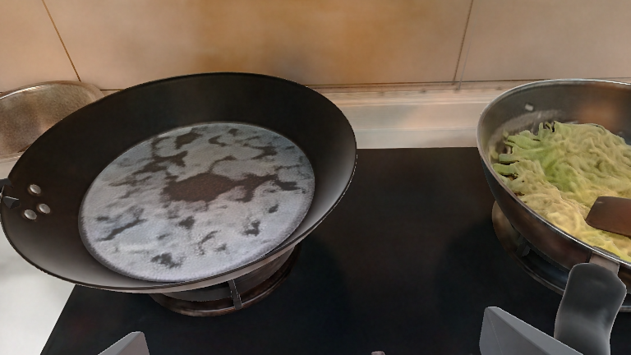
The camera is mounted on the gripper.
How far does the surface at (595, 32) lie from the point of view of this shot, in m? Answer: Maybe 0.601 m.
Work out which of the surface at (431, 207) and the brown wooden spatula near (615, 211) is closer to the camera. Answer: The brown wooden spatula near (615, 211) sits closer.
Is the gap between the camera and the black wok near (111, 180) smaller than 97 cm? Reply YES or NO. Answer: YES
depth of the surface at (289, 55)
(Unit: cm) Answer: Roughly 62.1 cm from the viewpoint.
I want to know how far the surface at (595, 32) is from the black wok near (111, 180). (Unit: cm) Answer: Roughly 69.9 cm in a straight line.
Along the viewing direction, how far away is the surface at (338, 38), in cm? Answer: 60.4 cm, roughly.
